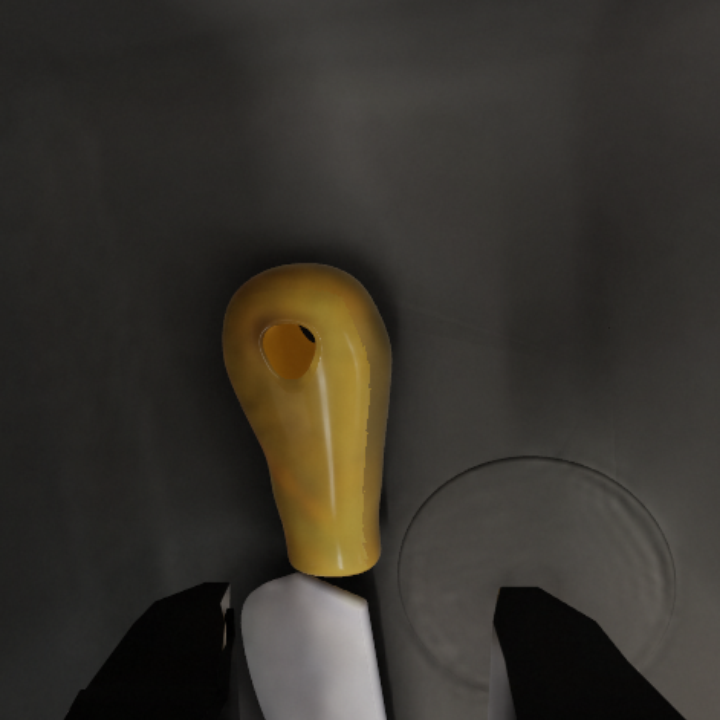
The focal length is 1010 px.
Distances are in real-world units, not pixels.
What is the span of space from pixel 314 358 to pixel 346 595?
4.9 cm

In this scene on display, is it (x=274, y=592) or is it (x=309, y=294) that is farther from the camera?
(x=274, y=592)

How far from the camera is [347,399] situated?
0.160 meters

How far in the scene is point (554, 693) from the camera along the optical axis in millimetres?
106

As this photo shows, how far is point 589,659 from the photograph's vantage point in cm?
11.3

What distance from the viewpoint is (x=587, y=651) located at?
4.53 inches

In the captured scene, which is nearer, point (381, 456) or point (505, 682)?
point (505, 682)

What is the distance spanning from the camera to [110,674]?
10.9 centimetres

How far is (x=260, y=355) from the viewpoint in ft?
0.524

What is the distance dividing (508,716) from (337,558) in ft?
0.224

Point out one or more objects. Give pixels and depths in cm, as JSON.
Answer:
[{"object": "knife", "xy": [303, 407], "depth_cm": 16.1}]

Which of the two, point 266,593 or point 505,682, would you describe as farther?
point 266,593

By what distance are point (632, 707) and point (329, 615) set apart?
0.284 feet

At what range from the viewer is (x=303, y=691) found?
7.50 inches

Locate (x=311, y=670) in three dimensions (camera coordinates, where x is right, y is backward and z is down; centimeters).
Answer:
(-0.9, -18.8, 5.9)

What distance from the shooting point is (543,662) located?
0.113m

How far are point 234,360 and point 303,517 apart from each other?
0.030m

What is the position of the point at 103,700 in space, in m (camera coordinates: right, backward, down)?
(-0.027, -0.104, 0.036)
